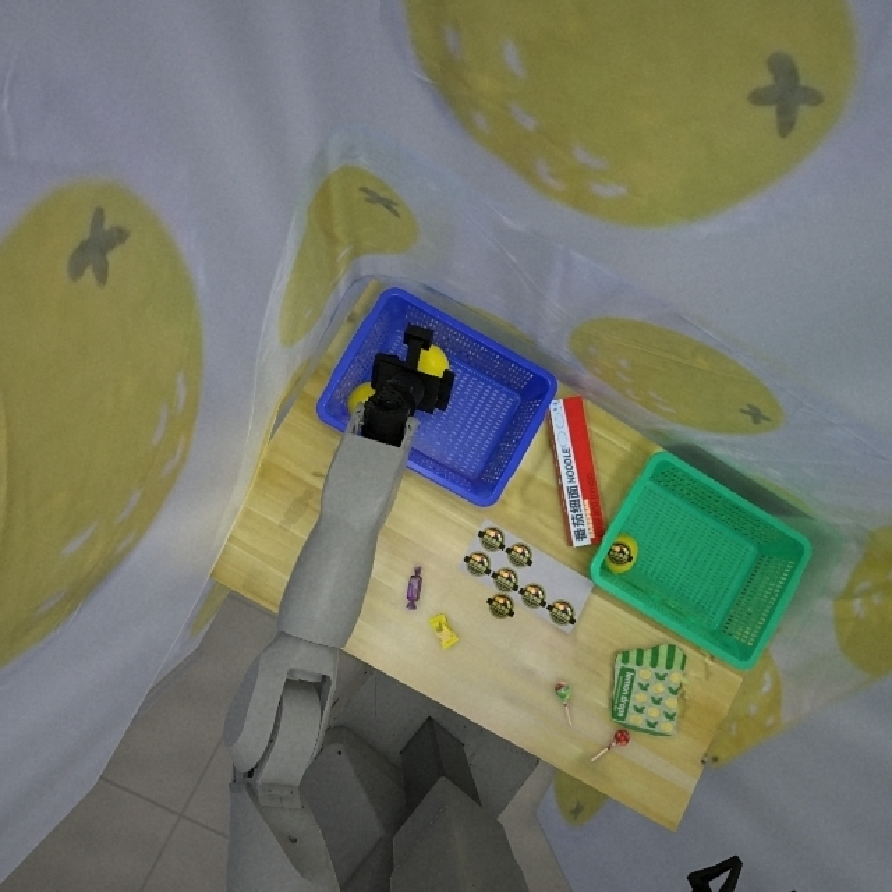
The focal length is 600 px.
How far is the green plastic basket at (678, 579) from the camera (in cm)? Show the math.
True span ≈ 35.2 cm
Edge pixels: (619, 510), (785, 610)
Span in the image = √((785 - 619)² + (610 - 510)²) = 194 px
Distance = focal length × true span / span in the image = 600 × 35.2 / 194 = 108.9 cm
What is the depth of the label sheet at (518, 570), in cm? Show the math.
True span ≈ 24.1 cm
Edge pixels: (471, 543), (582, 608)
Span in the image = √((582 - 471)² + (608 - 543)²) = 129 px
Distance = focal length × true span / span in the image = 600 × 24.1 / 129 = 112.1 cm
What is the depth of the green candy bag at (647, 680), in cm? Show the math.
True span ≈ 15.7 cm
Edge pixels: (640, 731), (652, 646)
Span in the image = √((652 - 640)² + (731 - 646)²) = 86 px
Distance = focal length × true span / span in the image = 600 × 15.7 / 86 = 109.5 cm
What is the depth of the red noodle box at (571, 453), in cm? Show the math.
True span ≈ 27.5 cm
Edge pixels: (562, 398), (587, 544)
Span in the image = √((587 - 562)² + (544 - 398)²) = 148 px
Distance = focal length × true span / span in the image = 600 × 27.5 / 148 = 111.5 cm
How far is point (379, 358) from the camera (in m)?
0.984
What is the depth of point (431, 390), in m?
0.975
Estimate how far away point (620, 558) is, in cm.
109.3
